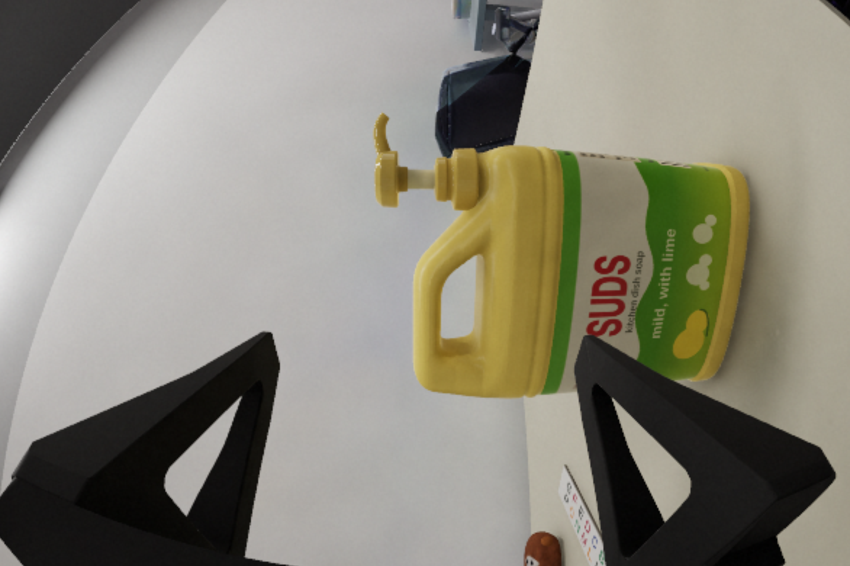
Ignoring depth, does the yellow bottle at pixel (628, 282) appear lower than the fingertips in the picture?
no
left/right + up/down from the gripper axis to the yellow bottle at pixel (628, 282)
4.5 in to the right and 1.4 in down
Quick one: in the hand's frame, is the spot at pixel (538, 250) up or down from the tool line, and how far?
0.7 in down
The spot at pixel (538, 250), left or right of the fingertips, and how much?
2.3 in to the right
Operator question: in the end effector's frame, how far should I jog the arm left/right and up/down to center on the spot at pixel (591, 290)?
3.5 in to the right and 1.5 in down
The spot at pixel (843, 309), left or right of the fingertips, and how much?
8.1 in to the right
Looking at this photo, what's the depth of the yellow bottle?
roughly 8.4 in
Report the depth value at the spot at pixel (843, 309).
roughly 5.1 in
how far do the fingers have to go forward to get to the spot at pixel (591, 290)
roughly 3.6 in
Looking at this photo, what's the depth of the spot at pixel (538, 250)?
roughly 8.2 in
